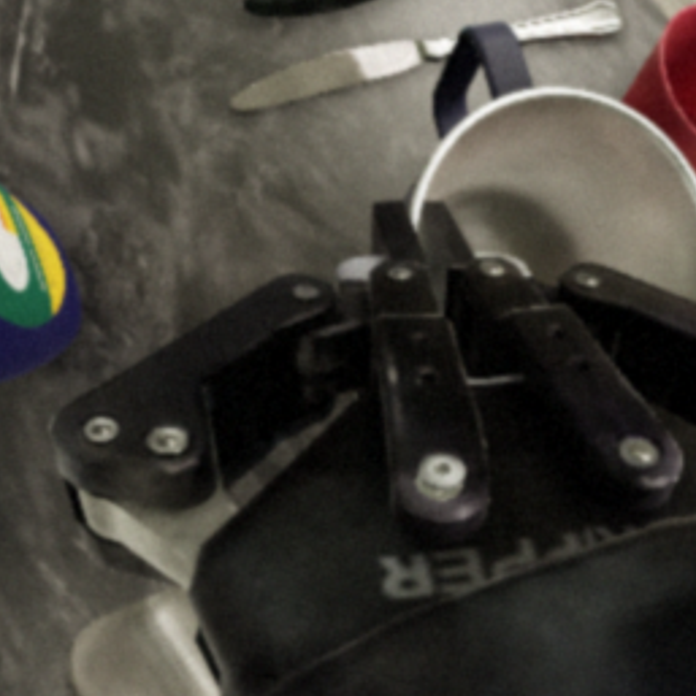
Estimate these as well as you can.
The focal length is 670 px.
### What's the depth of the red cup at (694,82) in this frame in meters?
0.304 meters

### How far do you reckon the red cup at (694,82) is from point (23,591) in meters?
0.436 meters

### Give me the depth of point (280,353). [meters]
0.132 meters

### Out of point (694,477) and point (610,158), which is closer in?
point (694,477)

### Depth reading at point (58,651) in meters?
0.301 meters

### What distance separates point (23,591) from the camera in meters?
0.301 meters

